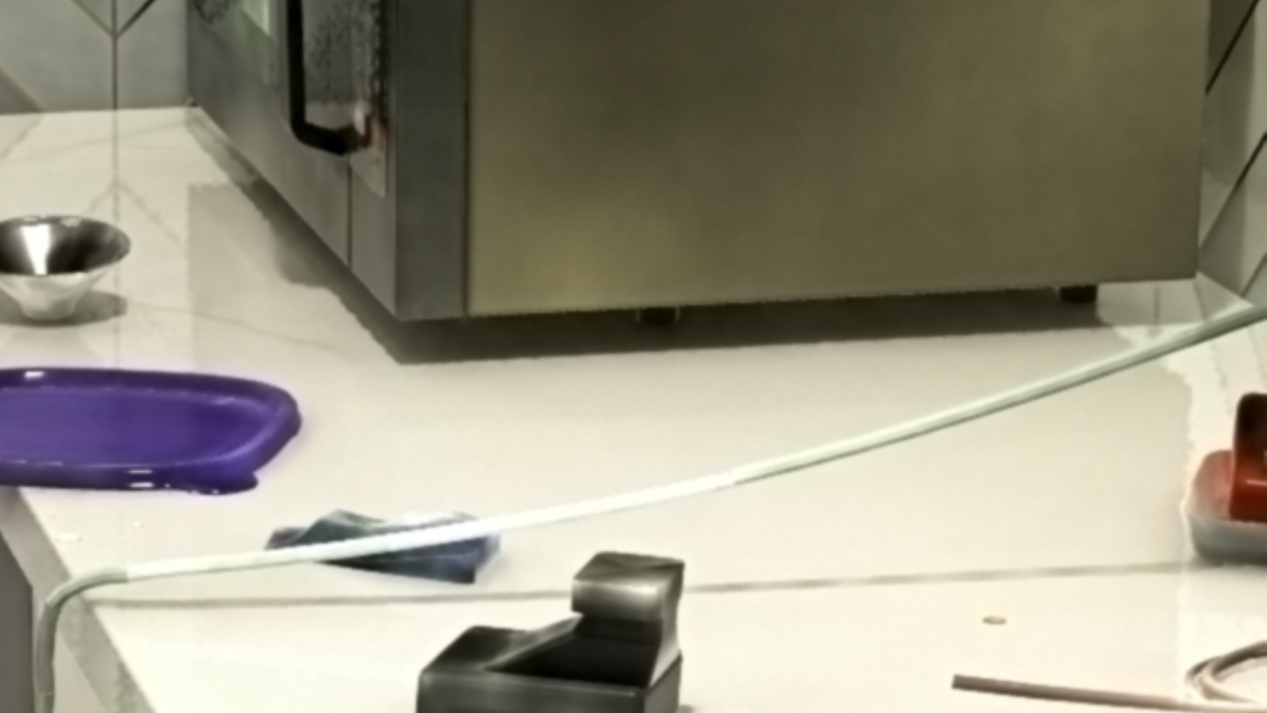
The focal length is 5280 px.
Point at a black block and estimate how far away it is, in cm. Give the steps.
Position in the image: (597, 701)
Endpoints: (455, 639), (682, 663)
Size in the image = sqrt((682 - 455)^2 + (663 - 639)^2) = 228 px
True size: about 8.8 cm
Depth = focal length * true size / size in the image = 5280 * 8.8 / 228 = 203.8 cm
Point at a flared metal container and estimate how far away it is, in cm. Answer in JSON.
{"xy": [35, 255], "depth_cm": 262.1}
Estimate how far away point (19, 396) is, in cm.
244.4
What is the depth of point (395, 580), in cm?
218.5
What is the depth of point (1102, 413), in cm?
245.2
